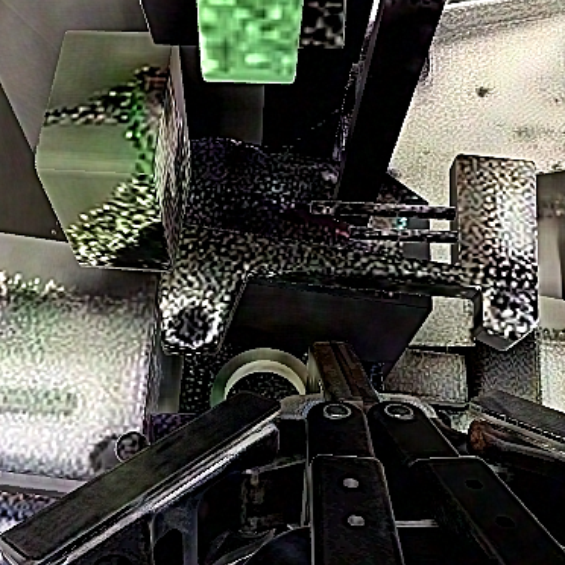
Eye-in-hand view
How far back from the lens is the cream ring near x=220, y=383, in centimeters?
Around 18.2cm
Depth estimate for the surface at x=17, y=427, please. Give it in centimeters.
Around 12.3cm
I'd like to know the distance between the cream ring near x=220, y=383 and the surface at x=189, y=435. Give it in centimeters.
Around 7.7cm
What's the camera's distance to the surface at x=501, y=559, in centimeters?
Around 8.0cm
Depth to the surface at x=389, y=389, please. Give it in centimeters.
Around 23.2cm
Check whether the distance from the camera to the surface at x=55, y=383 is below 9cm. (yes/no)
No
